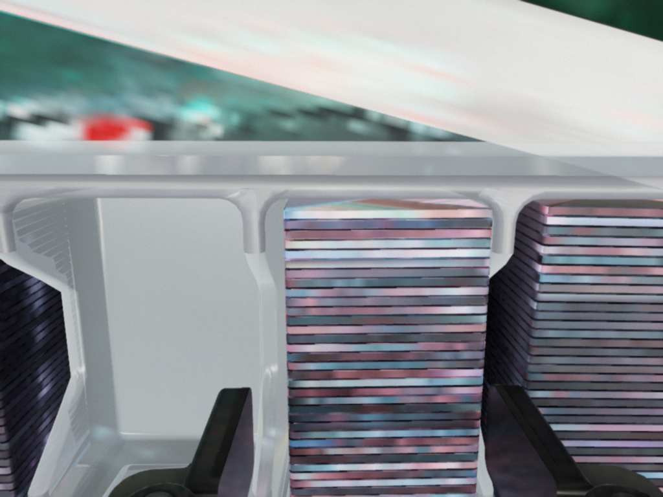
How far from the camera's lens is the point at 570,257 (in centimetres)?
12.6

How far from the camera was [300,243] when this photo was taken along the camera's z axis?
124mm

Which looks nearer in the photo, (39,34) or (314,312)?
(314,312)

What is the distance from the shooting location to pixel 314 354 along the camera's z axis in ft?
0.43

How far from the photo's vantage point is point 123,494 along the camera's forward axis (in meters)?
0.09

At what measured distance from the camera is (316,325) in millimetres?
129

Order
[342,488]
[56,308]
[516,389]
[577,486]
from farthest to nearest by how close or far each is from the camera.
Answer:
[56,308] > [342,488] > [516,389] > [577,486]

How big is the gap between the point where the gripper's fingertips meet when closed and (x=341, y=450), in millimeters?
14

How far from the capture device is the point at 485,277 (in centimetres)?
12.7

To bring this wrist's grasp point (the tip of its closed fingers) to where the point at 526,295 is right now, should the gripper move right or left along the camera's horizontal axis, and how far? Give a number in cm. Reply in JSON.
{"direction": "right", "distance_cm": 4.0}

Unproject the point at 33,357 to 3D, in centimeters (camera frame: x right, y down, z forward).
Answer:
(-8.2, 3.0, 14.6)

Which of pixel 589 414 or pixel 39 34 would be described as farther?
pixel 39 34

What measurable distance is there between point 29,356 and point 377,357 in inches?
3.69

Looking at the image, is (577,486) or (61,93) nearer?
(577,486)

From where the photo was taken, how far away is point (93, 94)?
6.36 inches

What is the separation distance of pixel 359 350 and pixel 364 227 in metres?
0.03

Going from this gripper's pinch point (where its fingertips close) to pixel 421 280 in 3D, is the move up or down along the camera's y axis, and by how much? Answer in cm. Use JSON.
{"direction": "up", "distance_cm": 3.3}

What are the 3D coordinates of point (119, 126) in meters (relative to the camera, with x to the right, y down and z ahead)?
(-0.065, -0.037, 0.164)

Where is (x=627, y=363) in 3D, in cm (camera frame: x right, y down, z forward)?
(7.3, 2.9, 13.3)

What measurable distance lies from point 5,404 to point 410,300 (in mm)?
104

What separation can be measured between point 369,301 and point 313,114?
0.07 m

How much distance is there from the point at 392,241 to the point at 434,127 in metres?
0.06

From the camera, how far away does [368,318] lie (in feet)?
0.42

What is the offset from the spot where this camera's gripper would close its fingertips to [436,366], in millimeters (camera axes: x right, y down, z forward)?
(17, -11, 2)

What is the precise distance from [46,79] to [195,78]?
1.76 inches

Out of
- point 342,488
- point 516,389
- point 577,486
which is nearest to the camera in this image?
point 577,486

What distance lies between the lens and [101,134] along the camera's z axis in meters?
0.16
